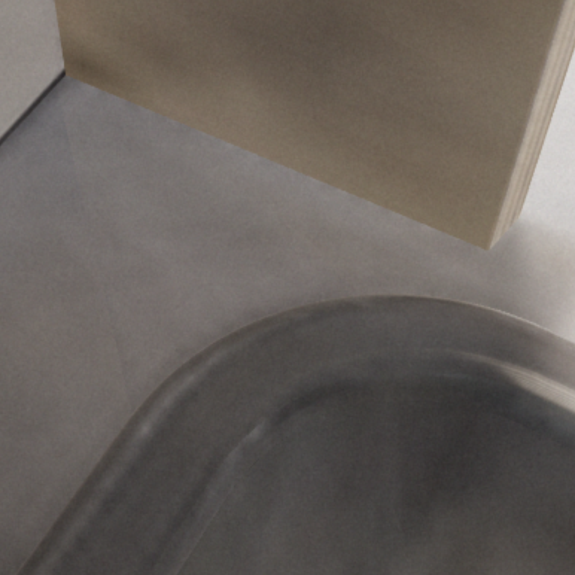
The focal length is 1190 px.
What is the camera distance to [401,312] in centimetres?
15.8

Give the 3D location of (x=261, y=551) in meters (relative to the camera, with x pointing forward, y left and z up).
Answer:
(0.166, 0.004, -0.037)

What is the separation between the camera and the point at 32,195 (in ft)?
0.572

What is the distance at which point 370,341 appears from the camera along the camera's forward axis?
155 mm

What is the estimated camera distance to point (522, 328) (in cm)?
15.8

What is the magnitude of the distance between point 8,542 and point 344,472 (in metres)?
0.049

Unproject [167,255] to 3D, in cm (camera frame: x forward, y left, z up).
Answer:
(16.9, 1.7, 0.5)

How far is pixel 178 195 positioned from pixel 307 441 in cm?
4.3

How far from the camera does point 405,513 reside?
179 mm

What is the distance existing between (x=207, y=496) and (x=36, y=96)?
73 millimetres

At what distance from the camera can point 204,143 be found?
181 mm

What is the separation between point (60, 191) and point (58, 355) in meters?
0.028

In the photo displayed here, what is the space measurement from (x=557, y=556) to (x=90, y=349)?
0.074 metres

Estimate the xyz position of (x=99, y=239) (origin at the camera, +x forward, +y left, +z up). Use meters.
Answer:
(0.170, 0.027, 0.007)

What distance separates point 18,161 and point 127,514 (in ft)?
0.207

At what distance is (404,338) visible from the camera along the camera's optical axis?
15.6cm

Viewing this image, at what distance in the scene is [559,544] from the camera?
0.561 ft

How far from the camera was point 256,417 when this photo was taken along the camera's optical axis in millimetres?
149
